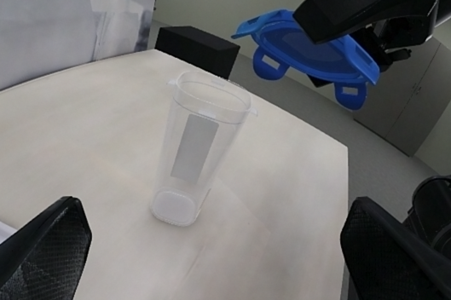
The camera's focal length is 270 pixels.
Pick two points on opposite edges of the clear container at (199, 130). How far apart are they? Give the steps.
Real span ≈ 16.2 cm
Opposite edges: (196, 217), (215, 75)
Apparent span = √((215 − 196)² + (217 − 75)²) = 143 px
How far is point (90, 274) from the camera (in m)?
0.239
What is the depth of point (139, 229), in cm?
30.2
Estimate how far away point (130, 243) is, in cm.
28.4
